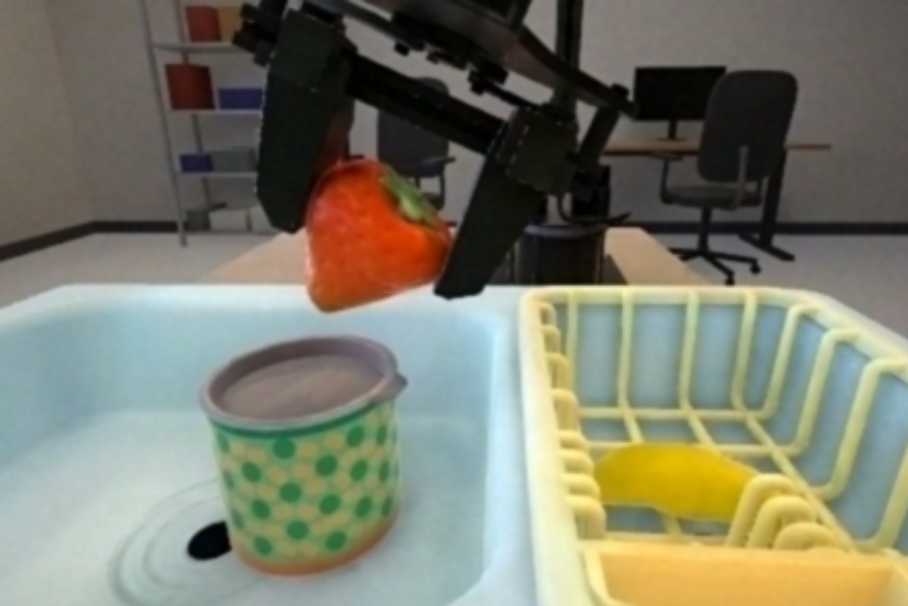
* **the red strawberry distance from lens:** 13.0cm
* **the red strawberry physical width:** 3.7cm
